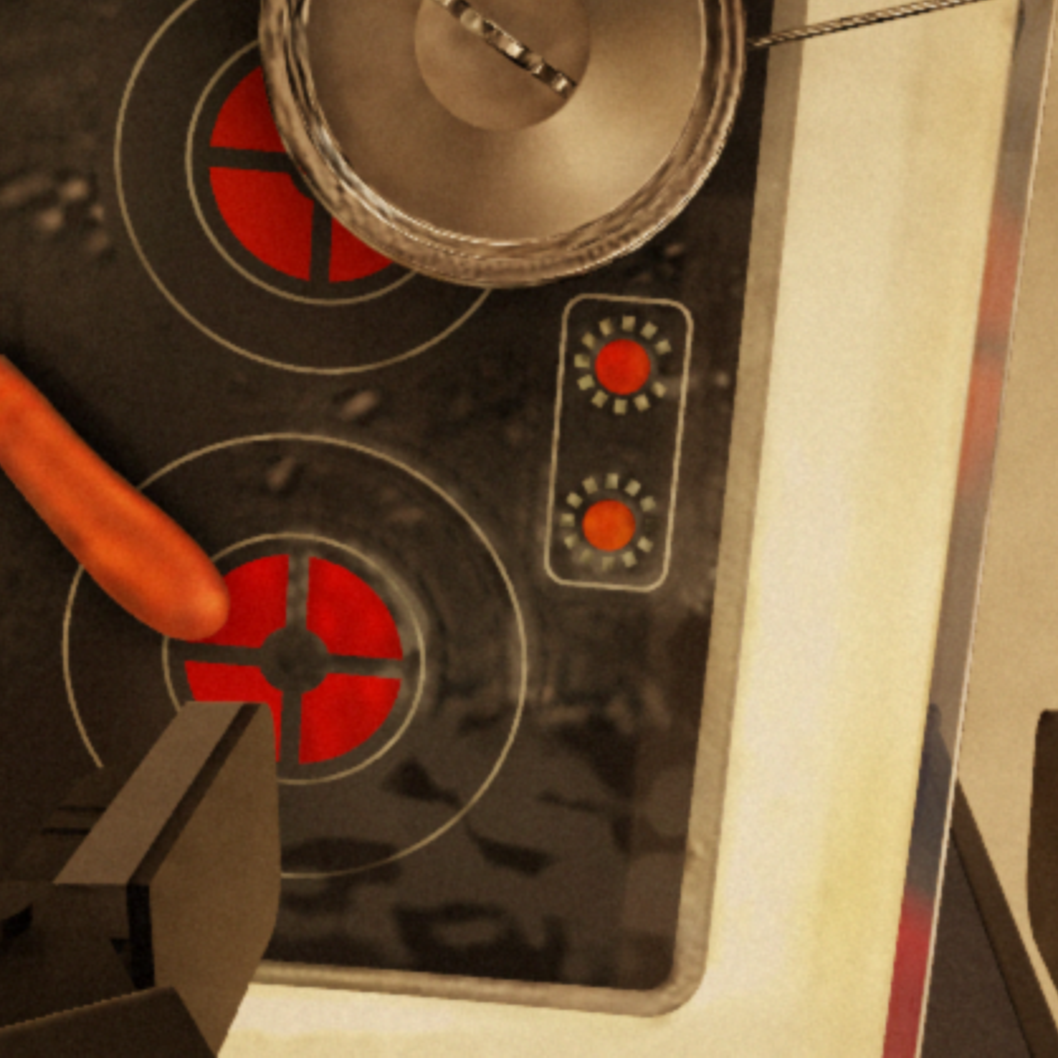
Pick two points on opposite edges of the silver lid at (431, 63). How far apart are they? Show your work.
True span ≈ 9.7 cm
Edges: (263, 63), (743, 63)
Apparent span = 743 - 263 = 480 px
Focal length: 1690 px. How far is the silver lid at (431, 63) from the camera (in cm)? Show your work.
Depth = focal length · true span / apparent span = 1690 · 9.7 / 480 = 34.2 cm
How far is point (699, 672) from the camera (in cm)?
39.6
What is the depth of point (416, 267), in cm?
34.9
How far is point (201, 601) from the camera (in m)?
0.382
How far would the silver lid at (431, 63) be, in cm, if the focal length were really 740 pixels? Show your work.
Depth = focal length · true span / apparent span = 740 · 9.7 / 480 = 15.0 cm
